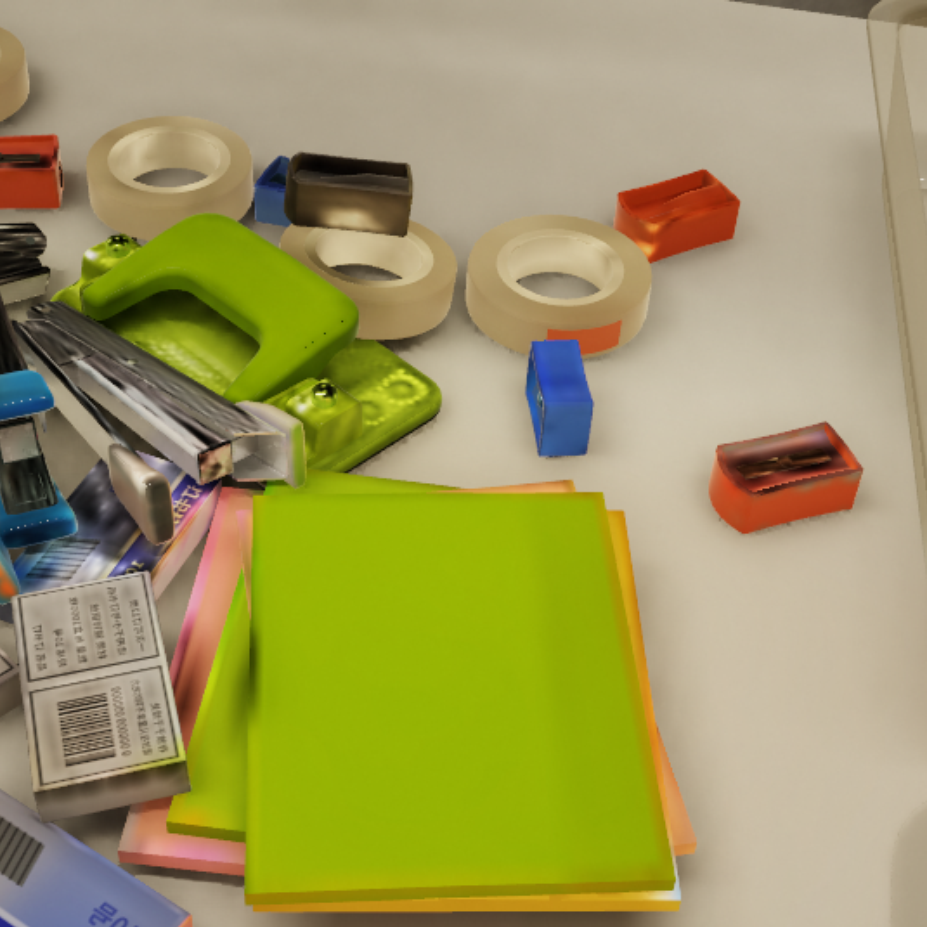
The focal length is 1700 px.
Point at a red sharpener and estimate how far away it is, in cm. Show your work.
Location: (823, 466)
Opposite edges: (708, 494), (859, 461)
Span in pixels = sqrt((859 - 708)^2 + (494 - 461)^2) = 155 px
True span ≈ 3.7 cm
Distance from the camera = focal length * true span / span in pixels = 1700 * 3.7 / 155 = 40.6 cm
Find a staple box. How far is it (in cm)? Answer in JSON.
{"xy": [113, 926], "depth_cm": 30.9}
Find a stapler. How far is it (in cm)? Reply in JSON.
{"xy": [144, 404], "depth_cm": 39.7}
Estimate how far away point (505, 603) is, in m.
0.354
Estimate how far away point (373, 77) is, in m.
0.548
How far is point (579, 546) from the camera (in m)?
0.368
